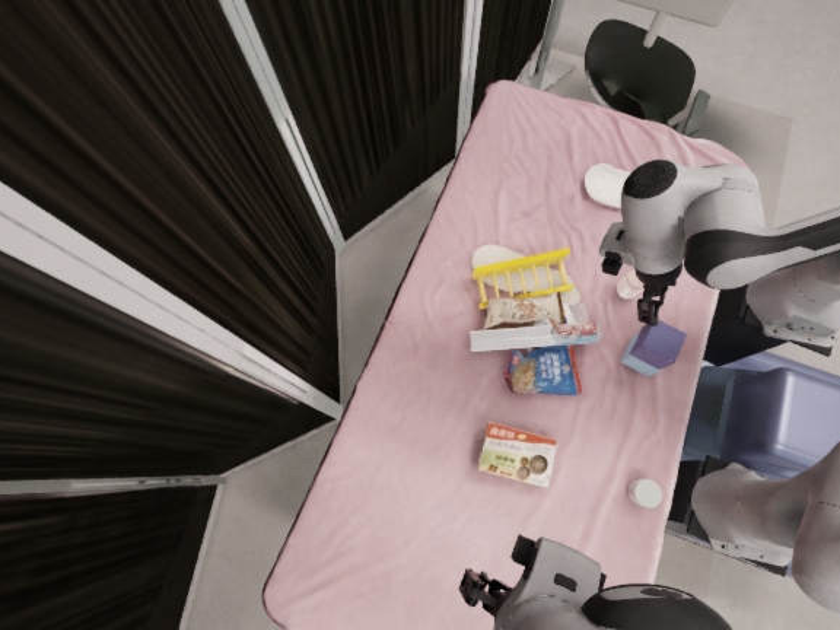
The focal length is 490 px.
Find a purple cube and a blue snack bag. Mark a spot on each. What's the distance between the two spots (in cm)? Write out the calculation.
Purple cube: at (654, 350), depth ≈ 98.7 cm
Blue snack bag: at (556, 376), depth ≈ 108.4 cm
Gap in the image plane ≈ 18.7 cm
Depth gap = 108.4 - 98.7 = 9.7 cm
Distance = sqrt(gap in the image plane^2 + depth gap^2) = sqrt(18.7^2 + 9.7^2) = 21.1 cm
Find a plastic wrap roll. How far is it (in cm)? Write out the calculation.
Position in the image: (568, 331)
Opposite edges: (469, 342), (600, 331)
Span in the image = sqrt((600 - 469)^2 + (342 - 331)^2) = 131 px
Real span ≈ 29.0 cm
Depth = focal length * real span / span in the image = 490 * 29.0 / 131 = 108.5 cm
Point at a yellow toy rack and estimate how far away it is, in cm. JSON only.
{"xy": [490, 269], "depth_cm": 109.4}
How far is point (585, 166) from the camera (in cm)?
127.8
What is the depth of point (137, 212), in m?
0.59
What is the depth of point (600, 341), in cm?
113.7
